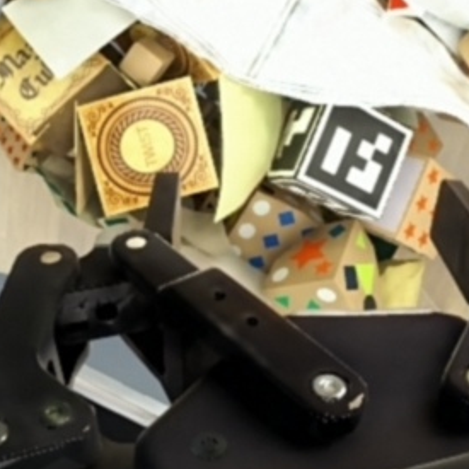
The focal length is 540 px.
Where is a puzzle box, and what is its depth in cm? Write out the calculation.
Position in the image: (128, 159)
Endpoints: (76, 161), (204, 133)
Size in the image = sqrt((204 - 76)^2 + (161 - 133)^2) = 131 px
True size ≈ 6.8 cm
Depth = focal length * true size / size in the image = 540 * 6.8 / 131 = 28.0 cm
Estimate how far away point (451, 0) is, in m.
0.27
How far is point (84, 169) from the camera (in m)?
0.28
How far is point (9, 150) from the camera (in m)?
0.31
